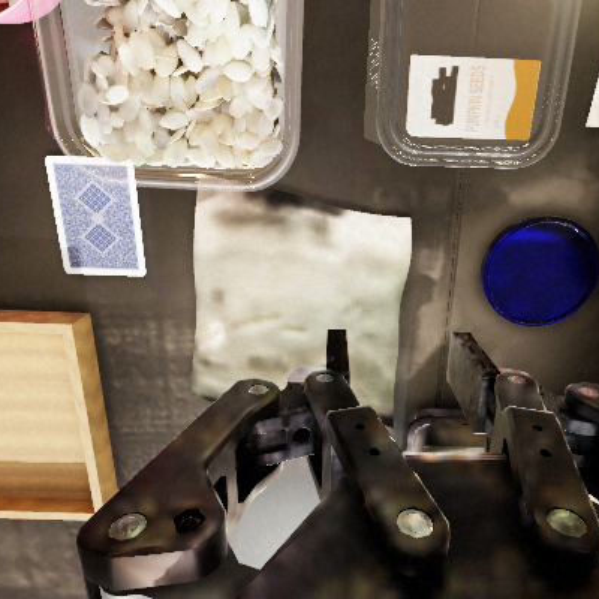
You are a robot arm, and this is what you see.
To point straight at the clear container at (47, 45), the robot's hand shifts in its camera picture up.
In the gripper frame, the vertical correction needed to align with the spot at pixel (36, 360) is 0.086m down.
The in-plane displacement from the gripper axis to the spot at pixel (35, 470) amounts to 0.297m to the left and 0.197m down.
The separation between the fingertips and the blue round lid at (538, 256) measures 0.206m.
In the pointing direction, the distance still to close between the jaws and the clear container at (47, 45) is 0.118m.
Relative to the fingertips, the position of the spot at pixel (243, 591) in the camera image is lower.
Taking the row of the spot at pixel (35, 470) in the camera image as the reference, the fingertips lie above it.
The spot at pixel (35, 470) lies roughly 0.397m from the fingertips.
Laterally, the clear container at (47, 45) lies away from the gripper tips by 0.179m to the left.
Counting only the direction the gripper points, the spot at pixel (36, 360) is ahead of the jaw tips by 0.175m.
